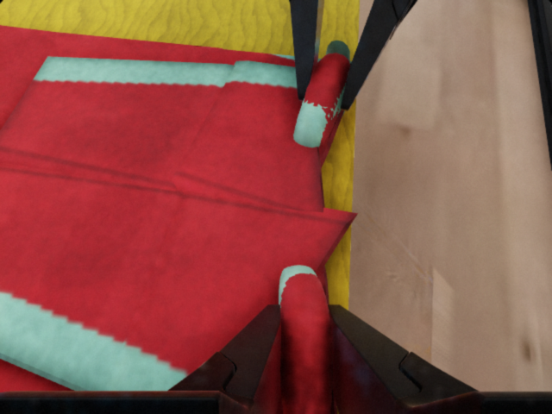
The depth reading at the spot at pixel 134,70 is 0.178 metres.
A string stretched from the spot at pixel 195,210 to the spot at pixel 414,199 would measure 0.166 metres.
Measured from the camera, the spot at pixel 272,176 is 0.149 metres away.
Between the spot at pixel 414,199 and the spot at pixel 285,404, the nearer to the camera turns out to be the spot at pixel 285,404.
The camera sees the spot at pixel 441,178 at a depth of 0.272 metres.
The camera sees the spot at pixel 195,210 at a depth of 0.140 metres.
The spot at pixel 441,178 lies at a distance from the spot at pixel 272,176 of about 0.163 metres.
